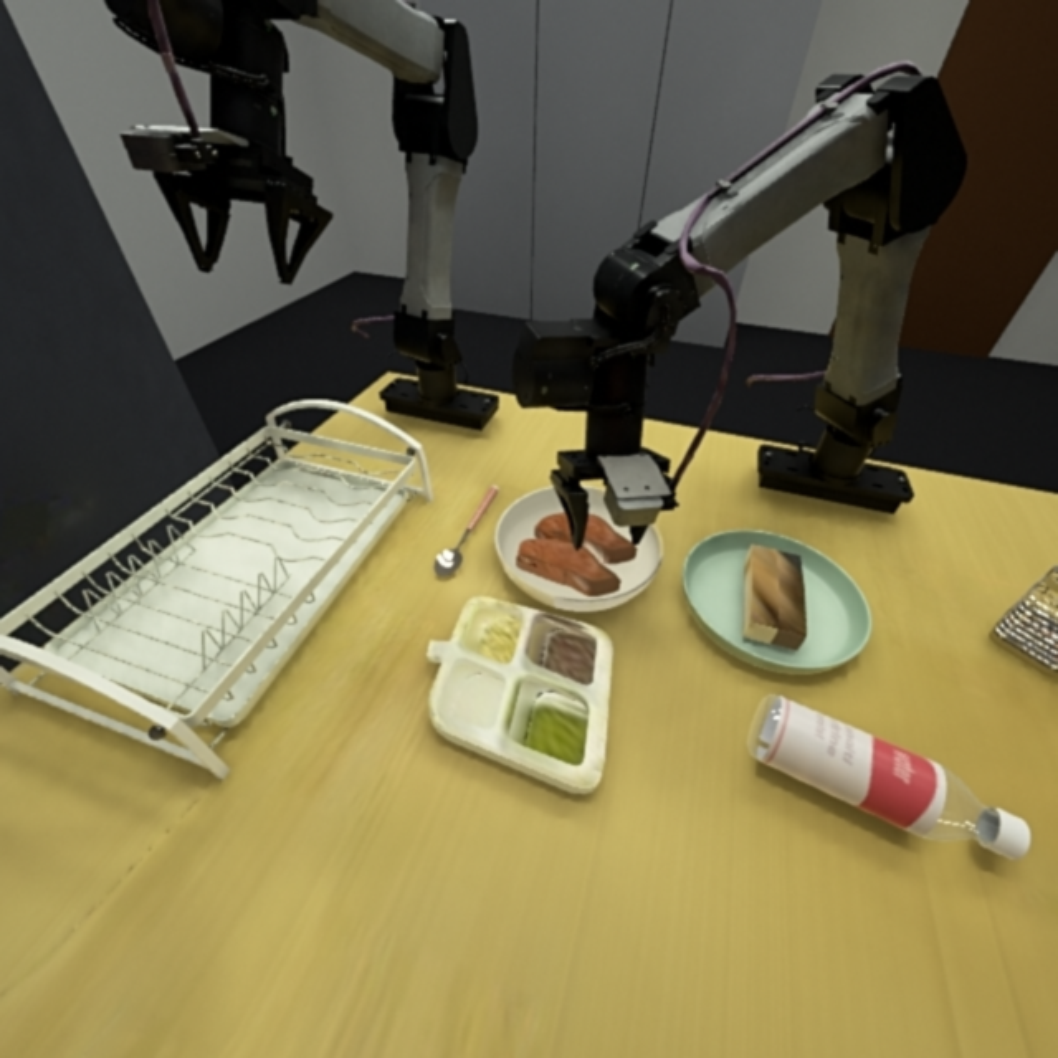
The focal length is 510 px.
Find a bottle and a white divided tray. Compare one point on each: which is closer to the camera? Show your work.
Bottle: at (928, 799), depth ≈ 39.1 cm
White divided tray: at (508, 652), depth ≈ 52.5 cm
Comparison: 39.1 < 52.5
Closer to the camera: bottle
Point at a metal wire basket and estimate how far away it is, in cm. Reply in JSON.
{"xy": [1012, 640], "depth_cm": 54.7}
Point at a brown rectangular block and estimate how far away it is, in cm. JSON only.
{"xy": [756, 572], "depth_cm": 58.7}
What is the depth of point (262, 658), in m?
0.514
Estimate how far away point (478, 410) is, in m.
0.825
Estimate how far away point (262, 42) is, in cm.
43.1
